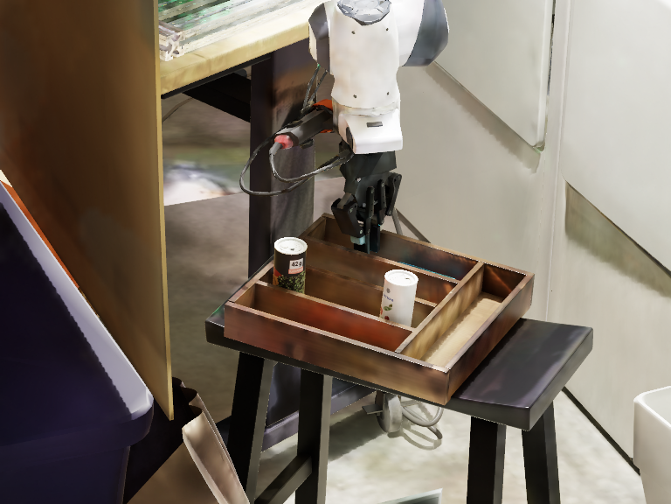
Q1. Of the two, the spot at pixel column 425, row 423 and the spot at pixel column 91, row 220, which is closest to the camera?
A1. The spot at pixel column 91, row 220

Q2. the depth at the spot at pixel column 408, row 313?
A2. 3.45 m

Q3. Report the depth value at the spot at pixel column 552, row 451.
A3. 3.61 m

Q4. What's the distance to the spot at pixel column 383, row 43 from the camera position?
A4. 3.46 m

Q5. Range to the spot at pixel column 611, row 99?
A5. 4.33 m

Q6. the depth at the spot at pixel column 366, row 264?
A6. 3.58 m

